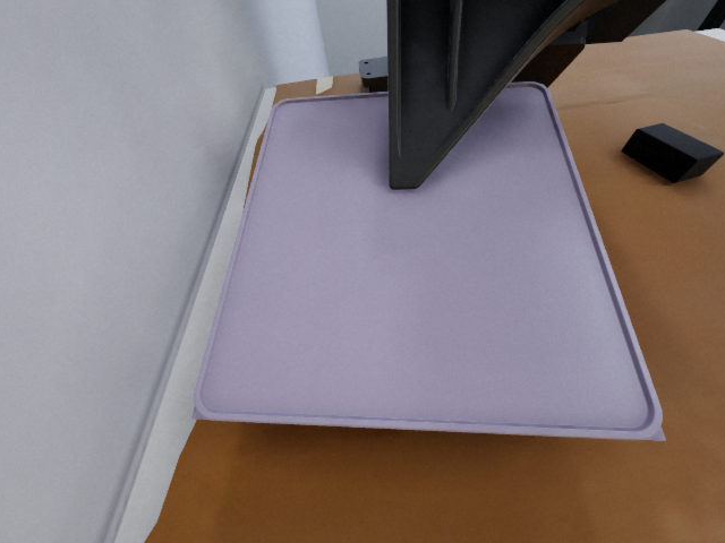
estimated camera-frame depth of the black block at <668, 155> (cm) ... 18.2
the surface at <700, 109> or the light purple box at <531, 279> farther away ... surface at <700, 109>
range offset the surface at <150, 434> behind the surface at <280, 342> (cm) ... 4.9
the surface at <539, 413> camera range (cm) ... 7.2
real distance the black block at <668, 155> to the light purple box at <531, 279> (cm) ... 21.7
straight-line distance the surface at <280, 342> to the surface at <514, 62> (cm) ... 12.8
